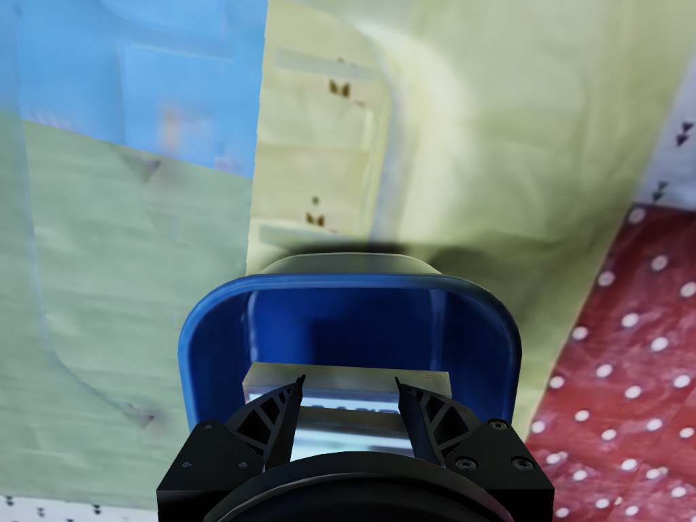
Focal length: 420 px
- depth to the surface at <313, 510>: 7 cm
- depth offset the surface at <234, 346> relative to the surface at <442, 456>: 12 cm
- depth diff the surface at <503, 350> - the surface at <288, 501>: 13 cm
- sensor-to-surface at <259, 505> distance: 8 cm
- the surface at <454, 440> range from camera: 13 cm
